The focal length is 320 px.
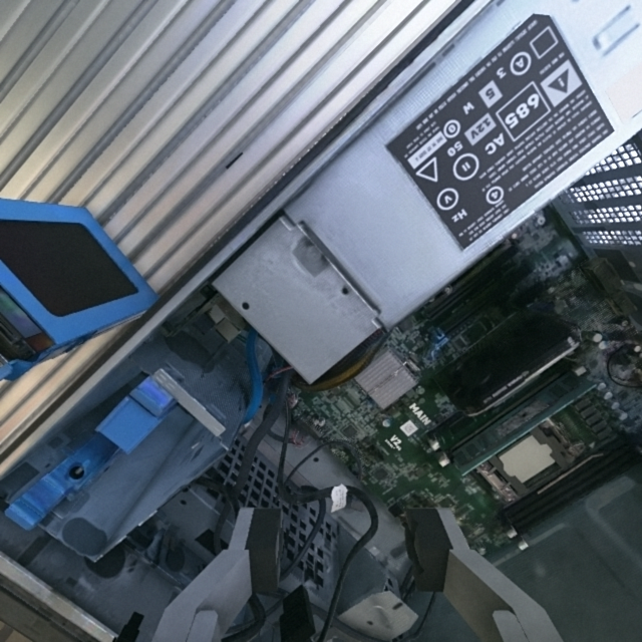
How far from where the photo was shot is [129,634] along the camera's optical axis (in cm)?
14.3

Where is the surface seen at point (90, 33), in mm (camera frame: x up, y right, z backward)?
(230, -184, -259)

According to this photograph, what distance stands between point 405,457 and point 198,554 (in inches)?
7.89

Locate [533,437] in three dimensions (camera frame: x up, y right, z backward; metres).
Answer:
(-0.111, 0.201, -0.307)

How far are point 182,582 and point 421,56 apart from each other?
0.330m

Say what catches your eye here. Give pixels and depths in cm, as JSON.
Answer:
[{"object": "black cable", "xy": [293, 500], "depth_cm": 20.8}, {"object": "memory module", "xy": [469, 459], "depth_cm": 29.5}]

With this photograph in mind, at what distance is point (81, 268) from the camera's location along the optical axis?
0.804 feet

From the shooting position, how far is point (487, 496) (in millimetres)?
337

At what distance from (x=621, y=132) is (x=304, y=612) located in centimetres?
22.4

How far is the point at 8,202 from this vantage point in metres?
0.218

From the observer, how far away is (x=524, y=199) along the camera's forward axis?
0.124m

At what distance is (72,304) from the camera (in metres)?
0.218

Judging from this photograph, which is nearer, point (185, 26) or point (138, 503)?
point (138, 503)

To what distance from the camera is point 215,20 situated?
0.868 ft

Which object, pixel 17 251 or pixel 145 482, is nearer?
pixel 17 251

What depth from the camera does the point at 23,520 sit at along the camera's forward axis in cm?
16.9

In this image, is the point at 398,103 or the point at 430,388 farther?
the point at 430,388

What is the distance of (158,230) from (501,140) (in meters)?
0.290
